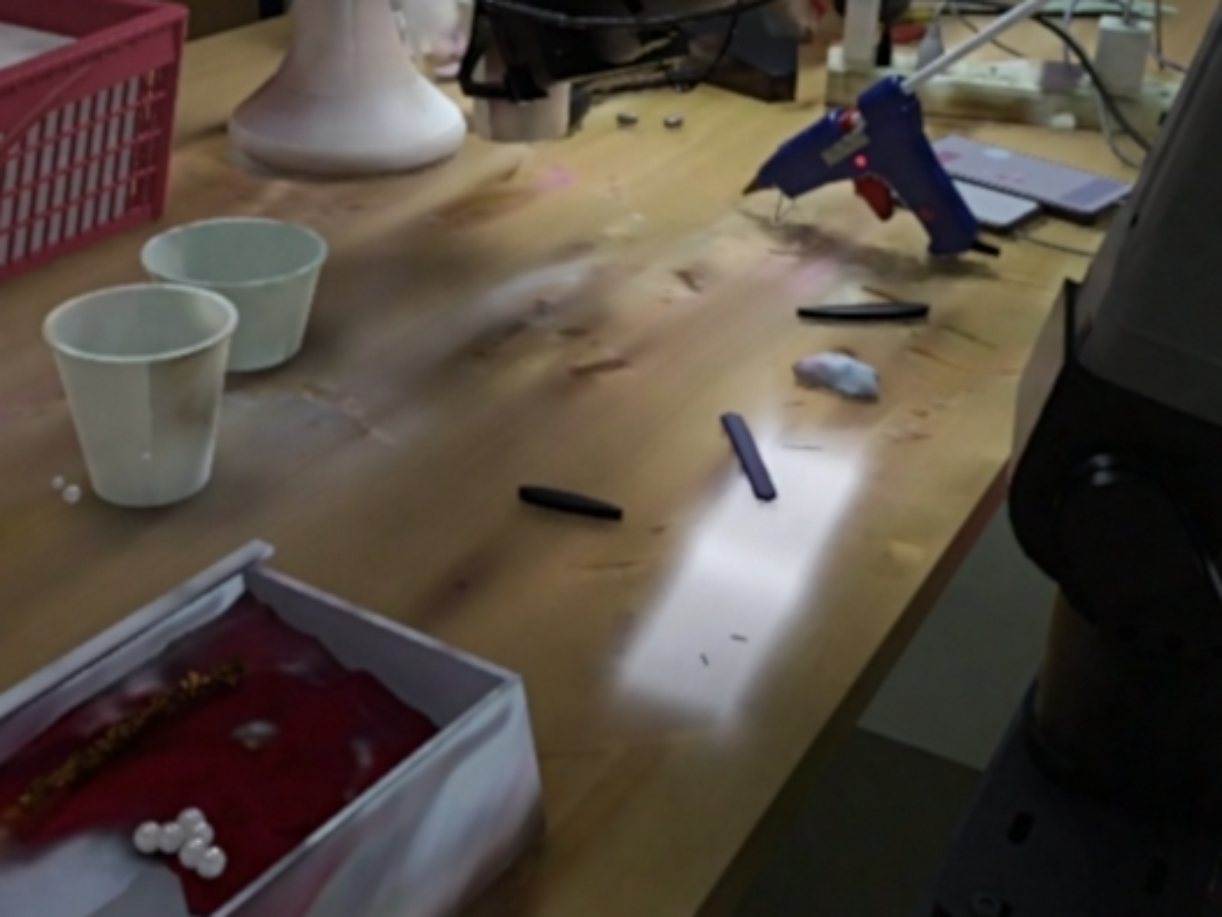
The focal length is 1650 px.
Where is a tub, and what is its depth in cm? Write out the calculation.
Pixel: (164, 375)
Edges: (127, 286), (195, 492)
Apparent size = sqrt((195 - 127)^2 + (492 - 286)^2) = 217 px
Real size: about 9.1 cm
Depth = focal length * real size / apparent size = 1650 * 9.1 / 217 = 69.2 cm
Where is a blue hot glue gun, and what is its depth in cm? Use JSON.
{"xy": [878, 136], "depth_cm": 95.6}
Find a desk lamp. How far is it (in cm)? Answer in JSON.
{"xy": [364, 94], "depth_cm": 105.1}
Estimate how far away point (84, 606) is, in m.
0.603
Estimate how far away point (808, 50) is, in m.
1.413
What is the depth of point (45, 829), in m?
0.431
